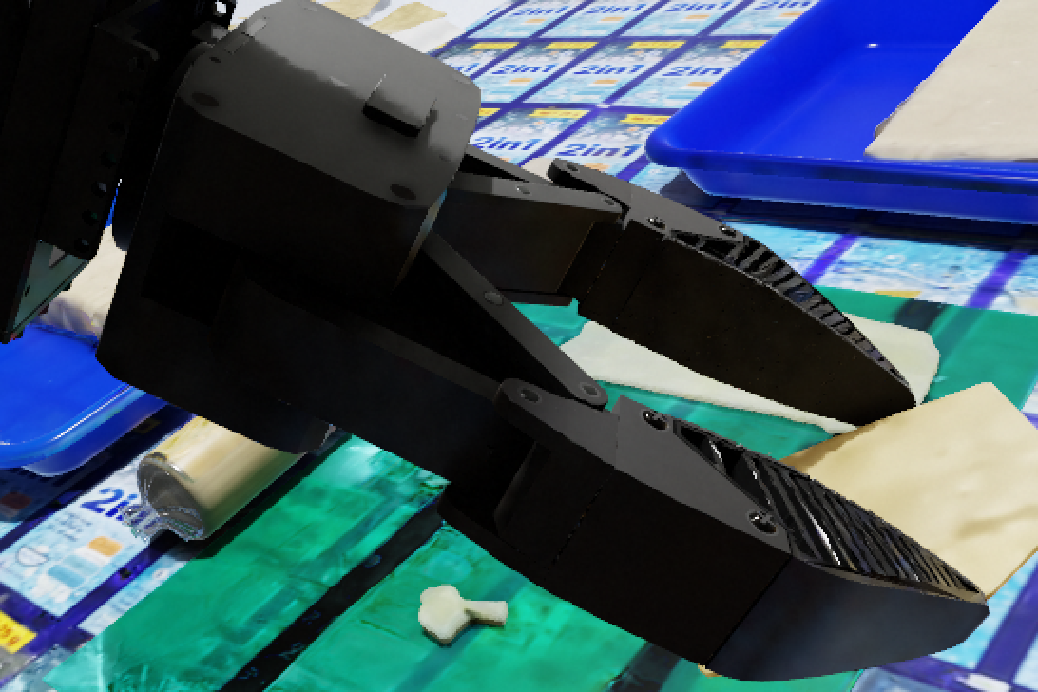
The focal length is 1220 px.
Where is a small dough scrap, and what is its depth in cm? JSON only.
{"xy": [449, 615], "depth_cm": 43.2}
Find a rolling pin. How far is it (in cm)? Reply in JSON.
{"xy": [200, 478], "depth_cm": 49.9}
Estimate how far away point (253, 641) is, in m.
0.456
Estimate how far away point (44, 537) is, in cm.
55.6
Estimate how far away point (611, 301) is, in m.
0.281
